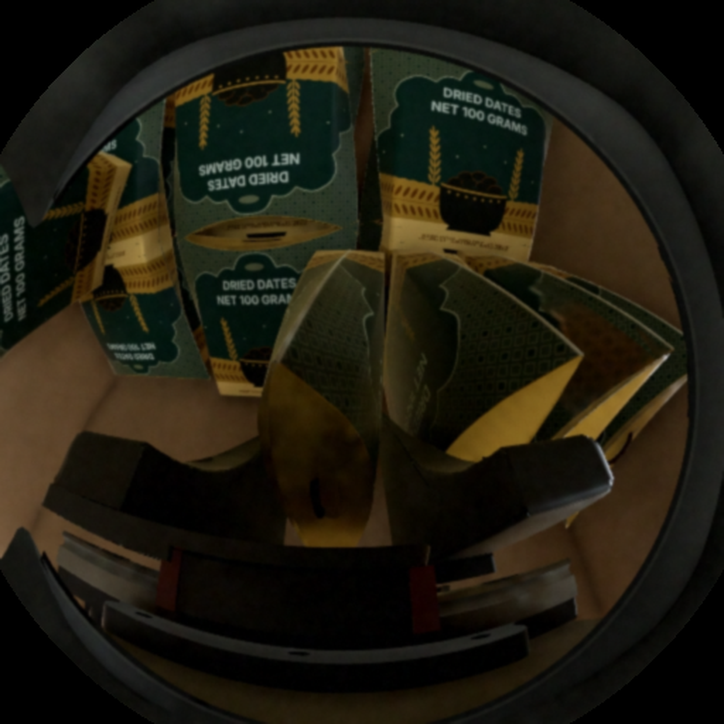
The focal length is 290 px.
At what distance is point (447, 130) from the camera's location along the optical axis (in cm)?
13.0

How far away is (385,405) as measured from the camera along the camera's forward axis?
0.26 m

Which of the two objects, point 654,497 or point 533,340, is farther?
point 654,497

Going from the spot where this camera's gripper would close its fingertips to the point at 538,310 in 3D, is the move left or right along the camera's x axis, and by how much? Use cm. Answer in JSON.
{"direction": "right", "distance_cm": 8.8}

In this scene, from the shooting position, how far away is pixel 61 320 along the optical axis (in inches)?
6.64

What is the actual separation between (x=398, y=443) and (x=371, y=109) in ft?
0.82

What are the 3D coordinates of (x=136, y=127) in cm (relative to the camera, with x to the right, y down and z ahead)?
(-16.1, -16.7, 10.9)

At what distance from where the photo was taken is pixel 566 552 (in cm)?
13.9

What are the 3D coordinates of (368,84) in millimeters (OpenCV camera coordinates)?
(5, -228, 158)

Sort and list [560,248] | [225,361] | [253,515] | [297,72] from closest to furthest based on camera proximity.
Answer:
[253,515], [297,72], [560,248], [225,361]

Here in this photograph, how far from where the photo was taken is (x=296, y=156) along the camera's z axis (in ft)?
0.46

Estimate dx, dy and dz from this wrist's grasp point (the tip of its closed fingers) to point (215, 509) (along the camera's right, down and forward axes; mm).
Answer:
(-19, 8, -89)

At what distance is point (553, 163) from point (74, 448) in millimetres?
296

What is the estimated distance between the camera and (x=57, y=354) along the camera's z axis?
165 millimetres

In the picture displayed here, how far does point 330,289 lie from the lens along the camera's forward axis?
8.1cm

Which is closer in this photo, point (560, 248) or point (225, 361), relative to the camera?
point (560, 248)

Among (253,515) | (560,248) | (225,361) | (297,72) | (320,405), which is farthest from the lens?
(225,361)

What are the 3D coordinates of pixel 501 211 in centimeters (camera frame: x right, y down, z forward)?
(9.4, -10.1, 16.0)

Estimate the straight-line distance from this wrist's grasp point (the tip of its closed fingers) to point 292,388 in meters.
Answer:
0.10

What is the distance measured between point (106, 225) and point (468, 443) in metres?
0.26

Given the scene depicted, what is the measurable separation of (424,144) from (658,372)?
17.5 cm

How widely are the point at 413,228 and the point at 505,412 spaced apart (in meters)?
0.14

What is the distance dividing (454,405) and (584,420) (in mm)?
54

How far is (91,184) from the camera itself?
9.6cm

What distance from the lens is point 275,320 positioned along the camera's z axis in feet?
0.67

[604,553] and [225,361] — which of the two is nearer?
[604,553]

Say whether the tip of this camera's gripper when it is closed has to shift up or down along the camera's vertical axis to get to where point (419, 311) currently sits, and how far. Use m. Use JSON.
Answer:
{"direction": "up", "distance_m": 0.046}
